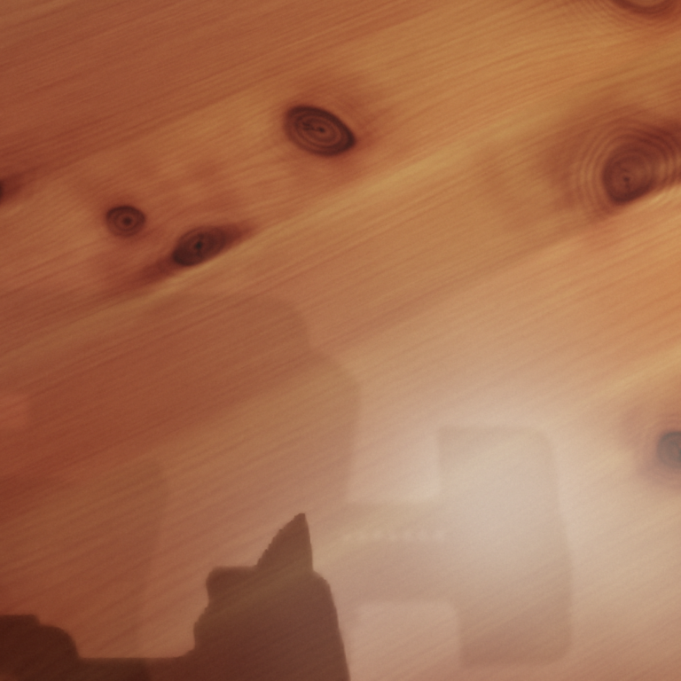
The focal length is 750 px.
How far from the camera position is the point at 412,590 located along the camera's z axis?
0.739 feet

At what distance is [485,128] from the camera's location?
0.258 m

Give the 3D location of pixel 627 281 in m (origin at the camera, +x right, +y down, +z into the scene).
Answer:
(0.096, -0.020, 0.251)

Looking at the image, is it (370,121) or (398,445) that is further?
(370,121)

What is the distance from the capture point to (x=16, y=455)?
8.85 inches

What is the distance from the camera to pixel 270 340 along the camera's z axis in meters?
0.238

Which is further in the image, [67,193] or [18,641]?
[67,193]

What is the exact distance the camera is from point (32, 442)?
226 mm

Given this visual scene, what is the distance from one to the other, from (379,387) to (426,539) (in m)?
0.049

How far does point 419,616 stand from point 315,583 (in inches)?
1.29

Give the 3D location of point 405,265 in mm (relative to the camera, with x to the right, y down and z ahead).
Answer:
(21, -25, 246)

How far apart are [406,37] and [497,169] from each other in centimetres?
5.8

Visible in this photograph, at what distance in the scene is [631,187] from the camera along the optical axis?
258 millimetres

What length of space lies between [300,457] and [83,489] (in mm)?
65

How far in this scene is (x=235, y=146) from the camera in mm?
250

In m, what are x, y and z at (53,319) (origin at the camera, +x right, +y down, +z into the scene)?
(-0.090, -0.007, 0.234)

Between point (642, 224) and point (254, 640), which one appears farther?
point (642, 224)

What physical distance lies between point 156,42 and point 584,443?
0.195 meters

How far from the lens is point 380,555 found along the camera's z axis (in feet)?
0.743

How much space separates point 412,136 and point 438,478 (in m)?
0.115

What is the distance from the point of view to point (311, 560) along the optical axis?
0.225m
